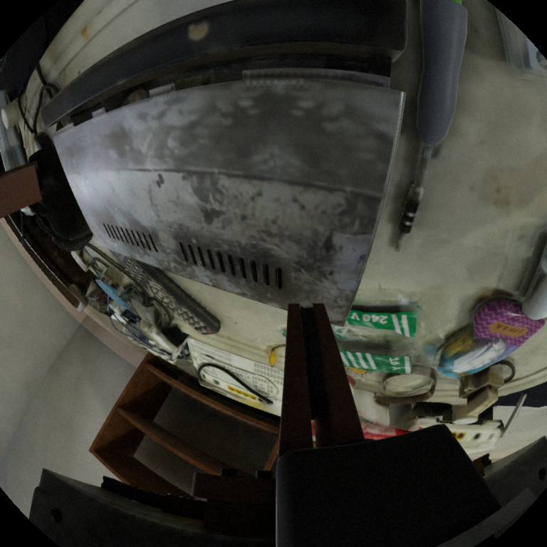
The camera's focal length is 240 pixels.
please estimate depth for the black remote control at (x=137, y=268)
1) 11.6 cm
2) 25.1 cm
2
sideways move needed to align with the spot at (x=208, y=331)?
1) 9.8 cm to the right
2) 9.8 cm to the left
2
How far does the hand have to reach forward to get level with the screwdriver?
1) 1.9 cm
2) 0.2 cm
3) 0.4 cm
4) 0.9 cm
1
How far forward must the end effector still travel before its fingertips come level with the spot at (x=208, y=331)?
1) 13.2 cm
2) 32.6 cm
3) 20.8 cm
4) 51.2 cm
1
How far would the fingers have to move in a straight line to touch the grey metal casing cover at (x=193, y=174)?
1) 15.4 cm
2) 8.3 cm
2
What side-to-side motion aligns the claw with the screwdriver?
1) 5.1 cm to the right
2) 5.1 cm to the left
1
